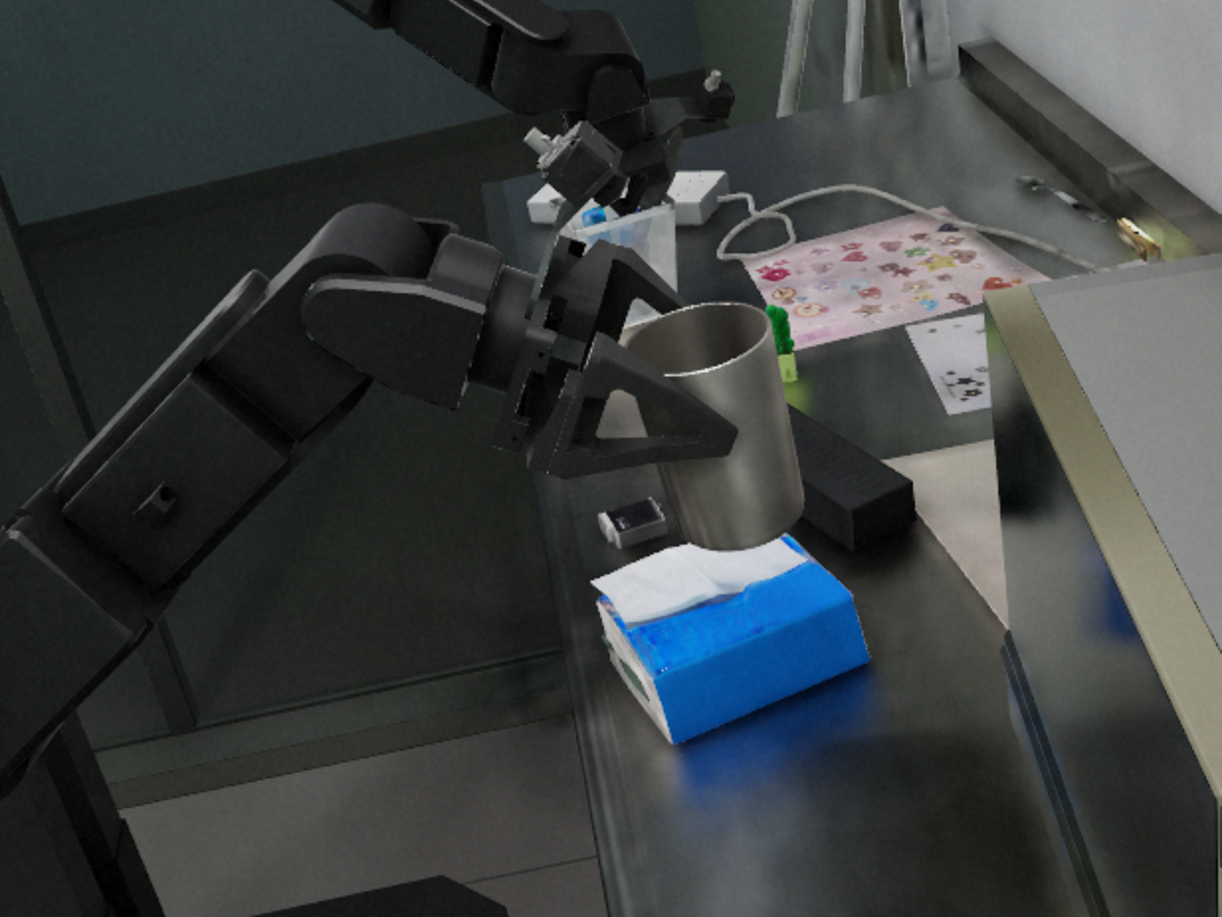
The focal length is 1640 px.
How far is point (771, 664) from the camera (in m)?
0.989
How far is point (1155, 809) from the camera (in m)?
0.572
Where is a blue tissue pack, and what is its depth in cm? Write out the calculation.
Pixel: (664, 628)
Edge pixels: (618, 669), (833, 577)
Span in the image = sqrt((833 - 618)**2 + (669 - 577)**2) = 234 px
Physical span ~ 14.5 cm
Distance = focal length * physical span / span in the image = 1640 * 14.5 / 234 = 101.6 cm
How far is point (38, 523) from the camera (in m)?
0.783
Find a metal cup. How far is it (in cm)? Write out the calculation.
Pixel: (715, 511)
Edge pixels: (690, 307), (754, 548)
Span in the image = sqrt((754 - 690)**2 + (548 - 307)**2) = 249 px
Physical span ~ 11.6 cm
Distance = focal length * physical span / span in the image = 1640 * 11.6 / 249 = 76.4 cm
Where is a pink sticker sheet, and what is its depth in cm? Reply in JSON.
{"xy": [836, 302], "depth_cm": 144.6}
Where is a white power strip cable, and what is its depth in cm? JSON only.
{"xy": [741, 256], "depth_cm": 156.1}
